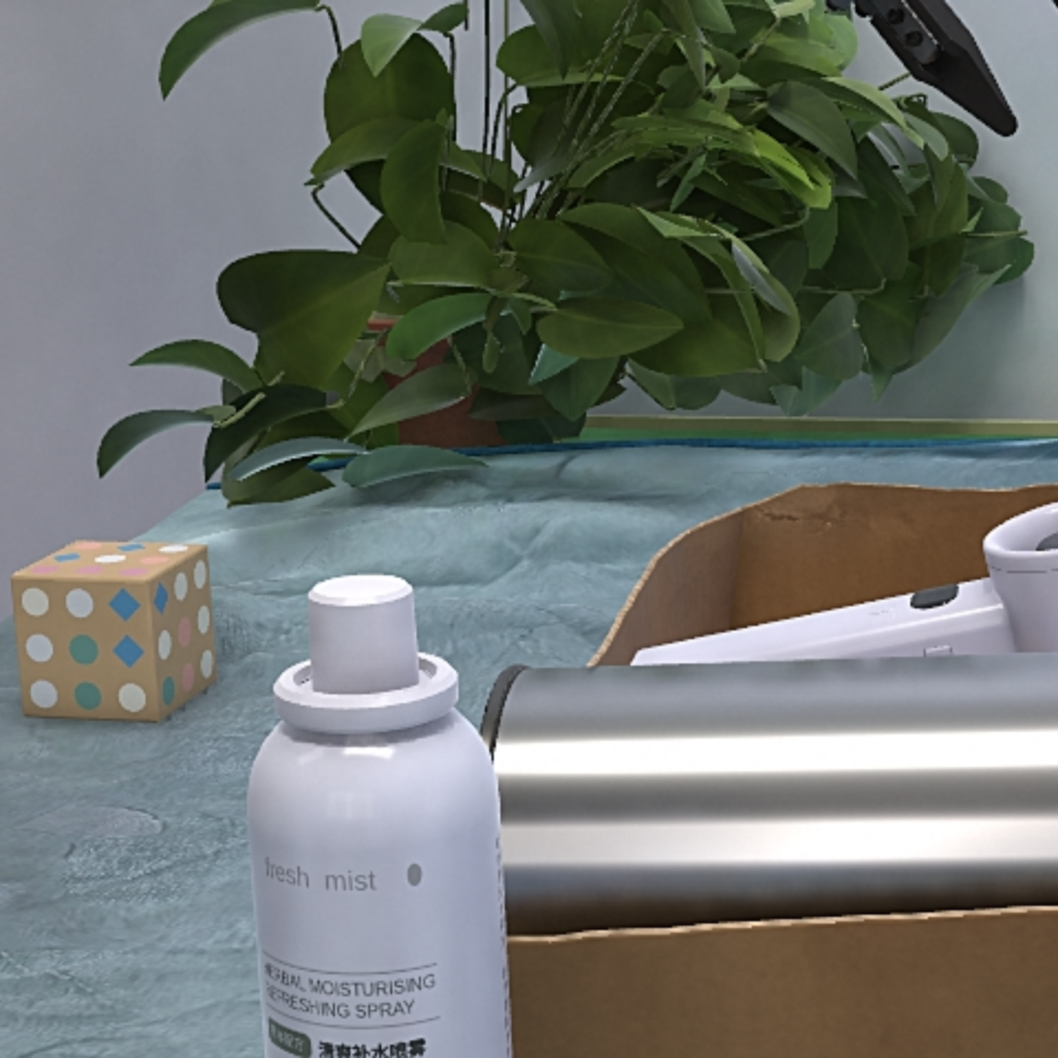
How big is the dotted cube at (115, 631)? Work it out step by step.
True size ≈ 7.7 cm
Opposite edges: (15, 639), (213, 624)
Size in the image = √((213 - 15)² + (639 - 624)²) = 199 px
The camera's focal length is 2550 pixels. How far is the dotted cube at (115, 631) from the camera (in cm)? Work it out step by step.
Distance = focal length × true size / size in the image = 2550 × 7.7 / 199 = 98.7 cm
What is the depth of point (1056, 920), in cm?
52.6
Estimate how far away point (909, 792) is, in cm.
54.4
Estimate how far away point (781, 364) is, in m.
1.36
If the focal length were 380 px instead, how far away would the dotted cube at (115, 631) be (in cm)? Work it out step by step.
Distance = focal length × true size / size in the image = 380 × 7.7 / 199 = 14.7 cm
